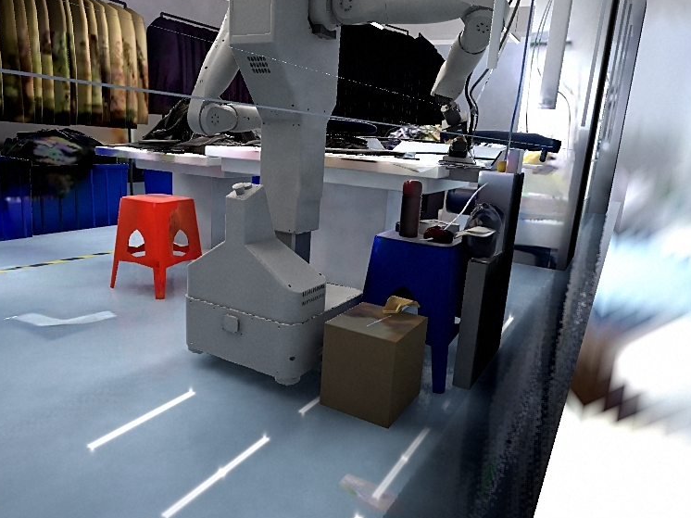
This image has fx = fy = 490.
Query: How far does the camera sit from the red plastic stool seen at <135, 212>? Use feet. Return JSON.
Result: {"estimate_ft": 8.1}
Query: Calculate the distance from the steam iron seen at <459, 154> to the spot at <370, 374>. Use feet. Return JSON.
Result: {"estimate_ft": 3.1}
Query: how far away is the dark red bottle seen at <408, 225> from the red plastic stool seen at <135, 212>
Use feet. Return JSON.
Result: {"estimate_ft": 4.8}
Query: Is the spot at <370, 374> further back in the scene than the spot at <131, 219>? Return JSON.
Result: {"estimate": false}
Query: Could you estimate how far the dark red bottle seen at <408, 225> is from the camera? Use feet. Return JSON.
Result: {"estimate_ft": 5.8}
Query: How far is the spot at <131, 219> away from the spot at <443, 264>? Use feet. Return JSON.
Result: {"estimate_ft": 5.4}
